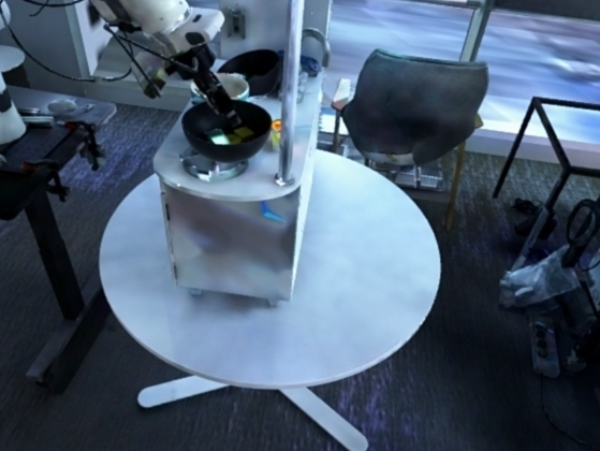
| the socket strip @ <541, 326> depth value | 216 centimetres. |
| the spot at <205, 276>/the lounge chair @ <411, 125> closer to camera | The spot at <205, 276>. |
| camera depth of the spot at <46, 101> | 169 centimetres. |
| measured distance the spot at <310, 42> to the lounge chair @ <411, 125> | 113 centimetres. |
| distance the spot at <245, 112> to the socket strip @ <541, 326> | 178 centimetres. |
